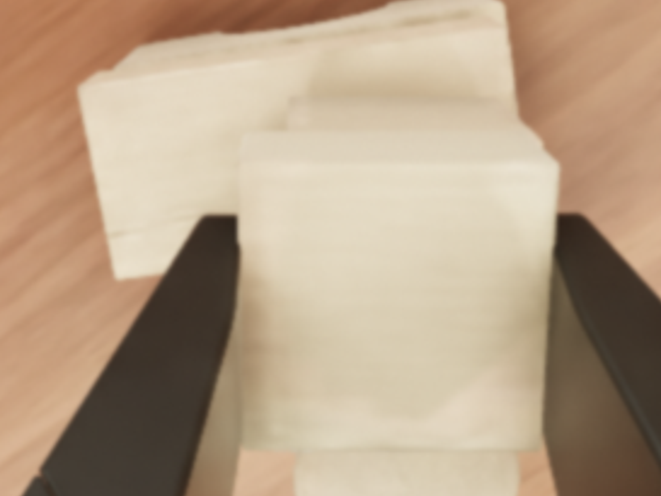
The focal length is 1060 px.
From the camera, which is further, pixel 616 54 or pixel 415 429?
pixel 616 54

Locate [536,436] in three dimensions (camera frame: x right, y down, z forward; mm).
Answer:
(20, 18, 104)

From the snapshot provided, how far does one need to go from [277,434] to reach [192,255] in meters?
0.02

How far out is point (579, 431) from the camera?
93 millimetres

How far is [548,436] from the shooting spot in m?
0.10

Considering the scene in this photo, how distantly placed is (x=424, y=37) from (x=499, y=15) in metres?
0.02

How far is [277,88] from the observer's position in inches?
5.76

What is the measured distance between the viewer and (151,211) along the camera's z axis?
0.496 feet

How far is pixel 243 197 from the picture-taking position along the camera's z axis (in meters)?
0.10

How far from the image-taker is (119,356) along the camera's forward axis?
0.276 feet

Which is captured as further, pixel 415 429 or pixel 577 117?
pixel 577 117

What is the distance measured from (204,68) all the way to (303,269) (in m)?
0.06

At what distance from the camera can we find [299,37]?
0.521 ft

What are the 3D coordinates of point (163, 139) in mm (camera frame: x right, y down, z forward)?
(-24, -15, 148)

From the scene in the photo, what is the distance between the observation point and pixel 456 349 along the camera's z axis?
0.330 feet

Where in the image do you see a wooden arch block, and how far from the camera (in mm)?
(388,13), 168 mm
